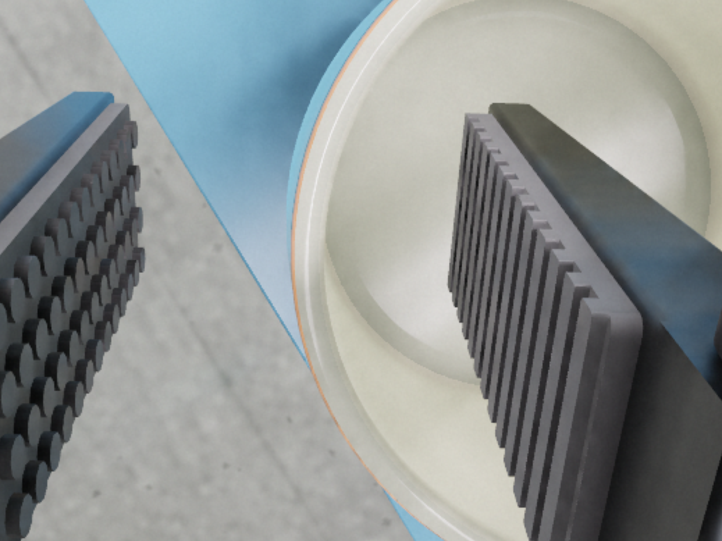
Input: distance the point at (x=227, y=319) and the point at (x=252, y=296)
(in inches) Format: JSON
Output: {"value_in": 1.7}
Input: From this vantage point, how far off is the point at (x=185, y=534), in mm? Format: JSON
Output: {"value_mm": 1144}
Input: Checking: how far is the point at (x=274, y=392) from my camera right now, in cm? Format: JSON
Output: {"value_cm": 111.3}
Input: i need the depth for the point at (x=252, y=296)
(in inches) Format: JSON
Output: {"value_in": 43.1}
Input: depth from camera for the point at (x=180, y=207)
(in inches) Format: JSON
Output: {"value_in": 42.4}
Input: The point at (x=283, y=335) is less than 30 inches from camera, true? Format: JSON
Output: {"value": false}
